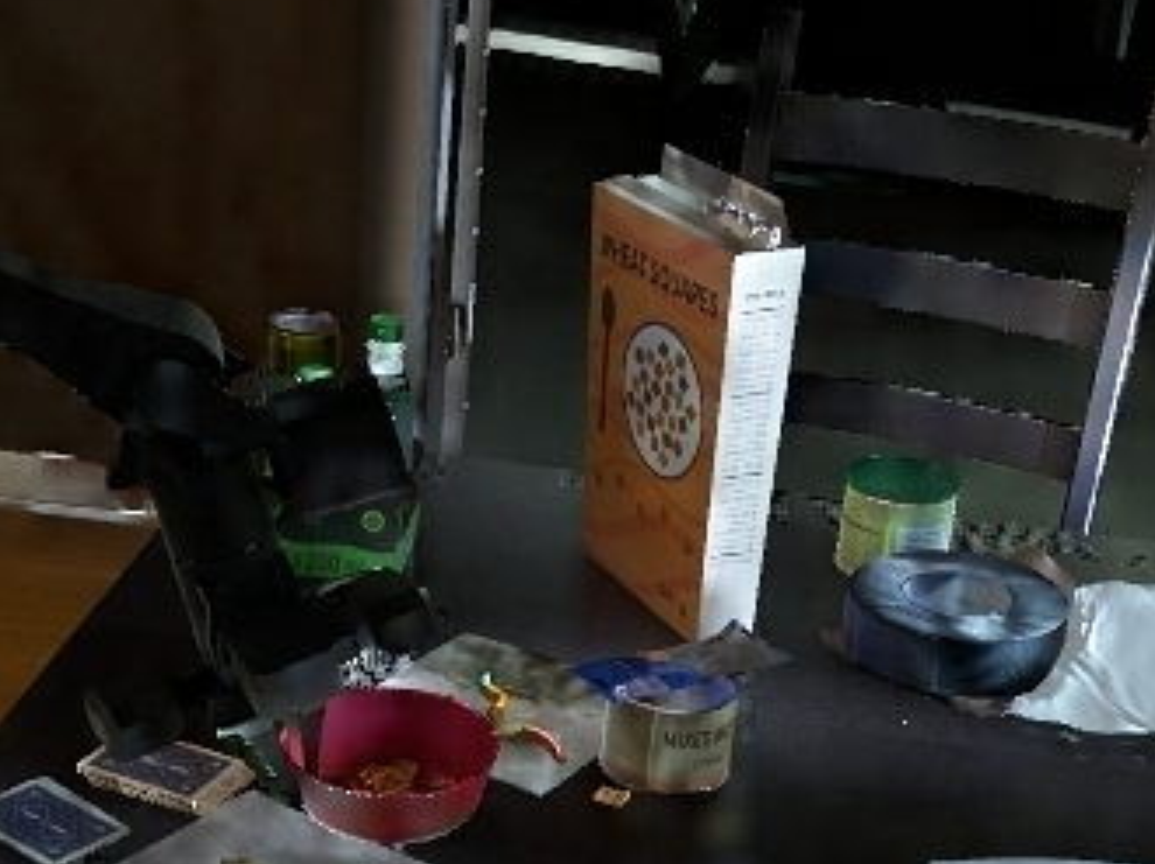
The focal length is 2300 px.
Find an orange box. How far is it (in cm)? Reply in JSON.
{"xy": [701, 365], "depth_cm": 157.7}
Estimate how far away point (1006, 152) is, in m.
2.16
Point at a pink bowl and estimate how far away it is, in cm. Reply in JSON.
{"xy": [400, 729], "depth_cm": 131.7}
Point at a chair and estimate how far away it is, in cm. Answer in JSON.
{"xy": [985, 162], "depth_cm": 217.2}
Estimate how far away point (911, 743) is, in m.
1.54
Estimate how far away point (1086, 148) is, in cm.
212.0
